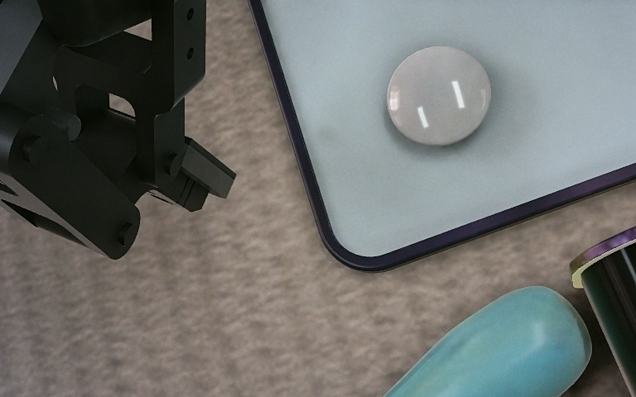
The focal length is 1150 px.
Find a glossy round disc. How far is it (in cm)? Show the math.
Position in the image: (439, 110)
Edges: (401, 133), (476, 58)
Size in pixels = sqrt((476 - 401)**2 + (133 - 58)**2) = 106 px
Real size ~ 2.9 cm
Distance = focal length * real size / size in pixels = 1150 * 2.9 / 106 = 31.5 cm
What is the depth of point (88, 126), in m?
0.25
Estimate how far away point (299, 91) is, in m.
0.34
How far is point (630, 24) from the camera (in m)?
0.32
